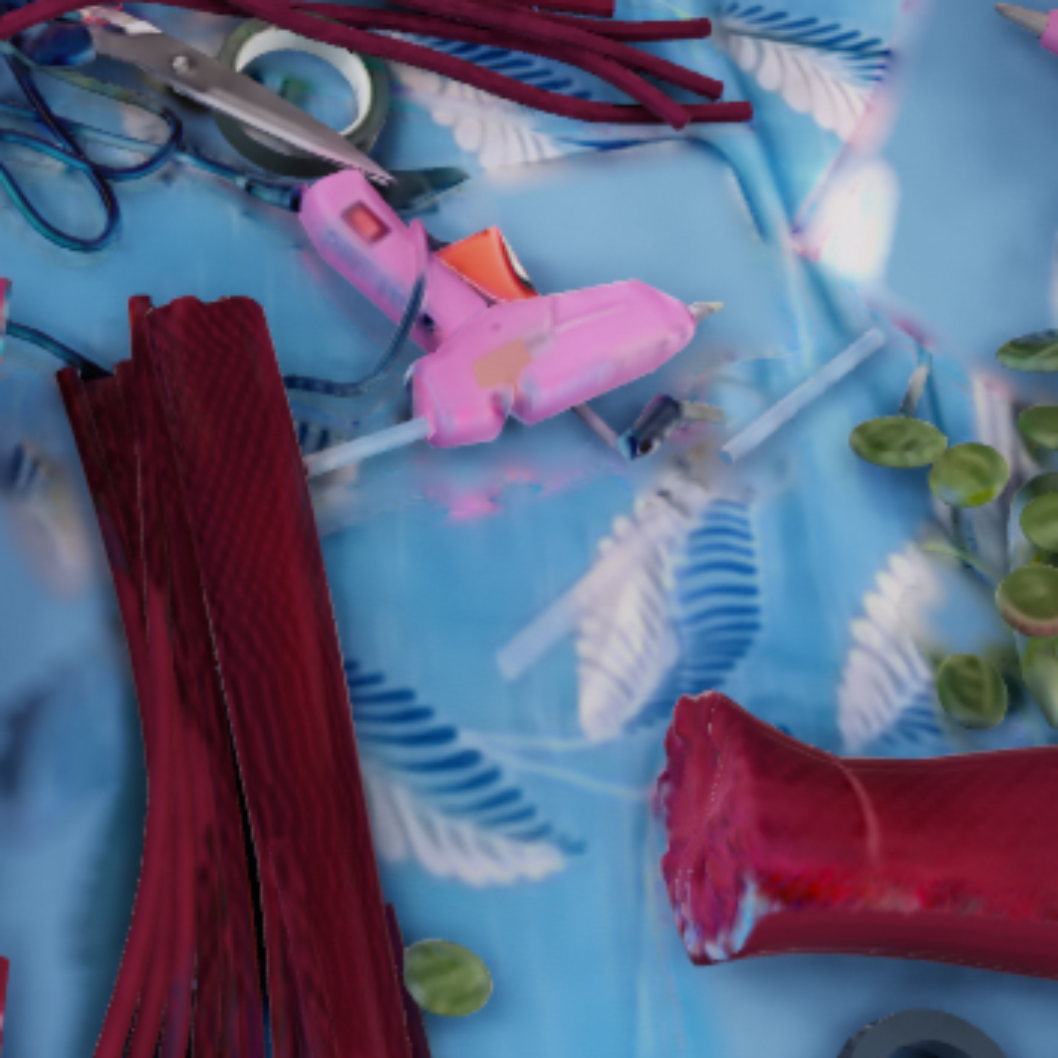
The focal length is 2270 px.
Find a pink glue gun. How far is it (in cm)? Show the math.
Position in the image: (608, 333)
Edges: (452, 245), (529, 424)
Span in the image = sqrt((529 - 452)^2 + (424 - 245)^2) = 195 px
Actual span: about 6.6 cm
Distance from the camera = focal length * actual span / span in the image = 2270 * 6.6 / 195 = 76.8 cm
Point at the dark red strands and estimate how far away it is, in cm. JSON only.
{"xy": [587, 61], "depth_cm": 81.0}
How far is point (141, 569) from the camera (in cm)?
69.0
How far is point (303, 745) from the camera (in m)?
0.66
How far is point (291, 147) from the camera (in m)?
0.77
